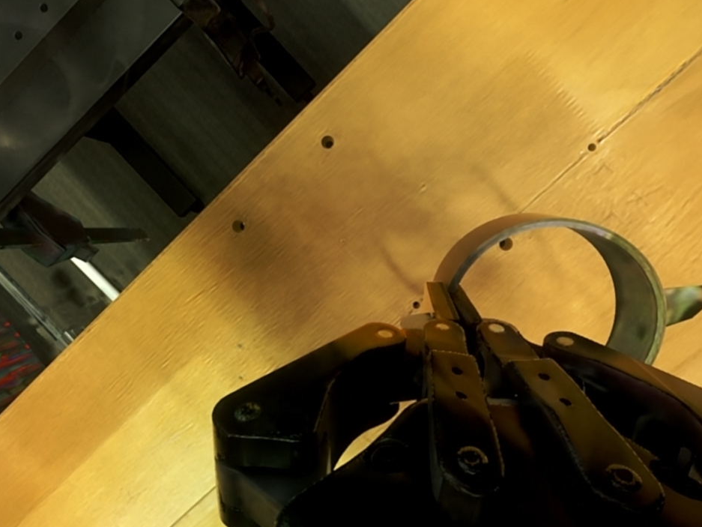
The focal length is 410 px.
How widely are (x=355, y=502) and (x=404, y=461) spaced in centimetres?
1.7

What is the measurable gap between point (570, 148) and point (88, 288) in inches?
51.76

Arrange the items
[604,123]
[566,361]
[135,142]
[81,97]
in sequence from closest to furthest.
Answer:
1. [566,361]
2. [604,123]
3. [81,97]
4. [135,142]

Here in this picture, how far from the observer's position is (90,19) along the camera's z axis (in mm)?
281

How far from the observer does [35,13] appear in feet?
0.887

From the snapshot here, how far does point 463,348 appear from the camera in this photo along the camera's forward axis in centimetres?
11.1

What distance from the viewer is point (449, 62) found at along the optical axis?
0.250m

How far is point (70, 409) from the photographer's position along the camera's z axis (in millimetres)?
294

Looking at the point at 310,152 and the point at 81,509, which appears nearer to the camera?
the point at 310,152

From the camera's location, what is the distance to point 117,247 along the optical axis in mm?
1179

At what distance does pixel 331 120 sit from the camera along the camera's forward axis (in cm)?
25.9

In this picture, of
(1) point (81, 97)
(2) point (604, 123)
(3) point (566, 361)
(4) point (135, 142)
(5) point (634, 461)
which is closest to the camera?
(5) point (634, 461)

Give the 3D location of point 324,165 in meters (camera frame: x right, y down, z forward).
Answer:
(-0.017, -0.064, 0.263)

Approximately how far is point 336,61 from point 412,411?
3.751 ft

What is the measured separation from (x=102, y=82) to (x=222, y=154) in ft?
2.888

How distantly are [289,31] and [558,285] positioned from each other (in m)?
1.077

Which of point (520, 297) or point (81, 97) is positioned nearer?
point (520, 297)

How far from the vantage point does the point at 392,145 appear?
0.847 feet

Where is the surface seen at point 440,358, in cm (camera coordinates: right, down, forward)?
(2.1, 2.3, 9.8)

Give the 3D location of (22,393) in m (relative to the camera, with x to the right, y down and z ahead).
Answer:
(-0.234, 0.093, 0.295)

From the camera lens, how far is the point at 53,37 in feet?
0.906

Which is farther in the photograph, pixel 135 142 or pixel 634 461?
pixel 135 142

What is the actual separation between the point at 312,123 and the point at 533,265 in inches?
6.65
